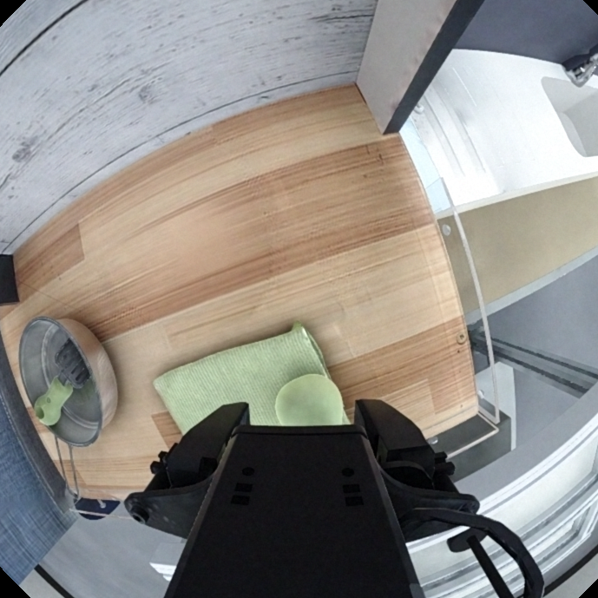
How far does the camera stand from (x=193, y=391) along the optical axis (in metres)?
0.160

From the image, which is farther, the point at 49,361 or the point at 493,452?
the point at 493,452

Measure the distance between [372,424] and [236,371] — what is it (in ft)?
0.307

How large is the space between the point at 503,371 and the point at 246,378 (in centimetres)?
61.0

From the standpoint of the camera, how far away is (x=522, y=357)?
1.333 feet

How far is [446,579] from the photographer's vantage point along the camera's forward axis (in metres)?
0.210

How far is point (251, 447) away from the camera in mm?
45

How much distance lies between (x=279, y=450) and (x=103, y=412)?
6.69 inches

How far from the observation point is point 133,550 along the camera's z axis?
2.644 feet

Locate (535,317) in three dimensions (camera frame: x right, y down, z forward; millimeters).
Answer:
(759, 61, 678)

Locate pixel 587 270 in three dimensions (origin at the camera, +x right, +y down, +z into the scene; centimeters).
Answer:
(109.3, -10.6, 65.7)

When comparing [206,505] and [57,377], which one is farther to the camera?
[57,377]

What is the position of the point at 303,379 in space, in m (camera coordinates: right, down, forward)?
(0.002, 0.040, 0.135)

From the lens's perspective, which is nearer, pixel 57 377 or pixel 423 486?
pixel 423 486

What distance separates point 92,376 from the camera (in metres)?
0.136

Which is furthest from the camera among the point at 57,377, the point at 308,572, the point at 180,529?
the point at 57,377

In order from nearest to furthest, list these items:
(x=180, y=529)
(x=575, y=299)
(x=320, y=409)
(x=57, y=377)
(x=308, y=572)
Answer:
(x=308, y=572)
(x=180, y=529)
(x=320, y=409)
(x=57, y=377)
(x=575, y=299)

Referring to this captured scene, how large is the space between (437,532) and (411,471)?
2.4cm

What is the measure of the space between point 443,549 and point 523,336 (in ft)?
2.400

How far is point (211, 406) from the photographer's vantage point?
0.160 metres

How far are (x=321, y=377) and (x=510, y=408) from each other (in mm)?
661

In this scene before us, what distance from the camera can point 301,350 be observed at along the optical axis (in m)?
0.152

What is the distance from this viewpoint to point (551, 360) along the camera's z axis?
13.77 inches
